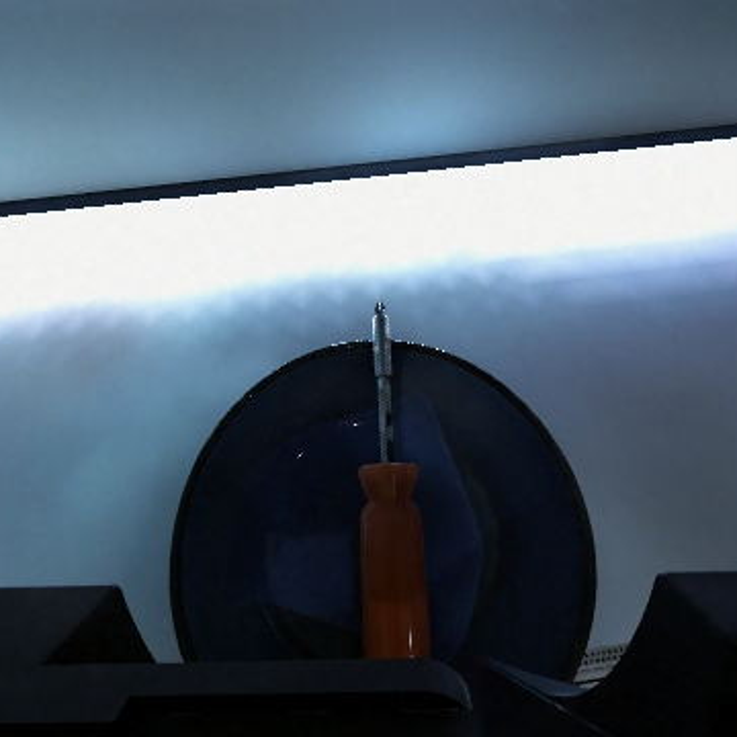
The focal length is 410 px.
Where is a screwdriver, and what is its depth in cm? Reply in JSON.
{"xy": [398, 604], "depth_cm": 17.6}
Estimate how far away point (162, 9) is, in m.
0.25
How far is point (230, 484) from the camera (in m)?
0.21
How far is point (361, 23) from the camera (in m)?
0.27
